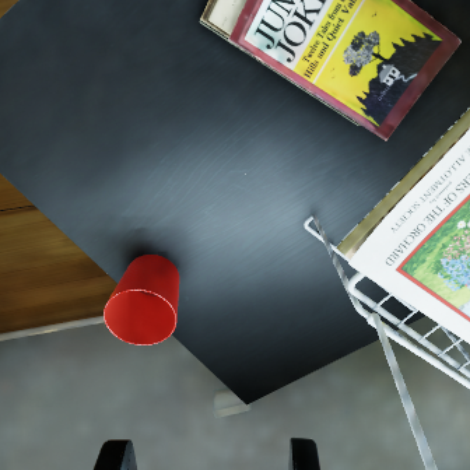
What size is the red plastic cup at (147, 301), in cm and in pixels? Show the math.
True size ≈ 10.5 cm
Endpoints: (125, 341), (171, 261)
Apparent size = √((171 - 125)² + (341 - 261)²) = 92 px
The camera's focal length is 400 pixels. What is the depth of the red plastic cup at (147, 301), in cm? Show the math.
Distance from the camera = focal length × true size / apparent size = 400 × 10.5 / 92 = 45.7 cm
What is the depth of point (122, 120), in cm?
40.2
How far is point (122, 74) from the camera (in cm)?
38.1
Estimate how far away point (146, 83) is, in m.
0.385
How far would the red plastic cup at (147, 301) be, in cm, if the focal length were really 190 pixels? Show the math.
Distance from the camera = focal length × true size / apparent size = 190 × 10.5 / 92 = 21.7 cm
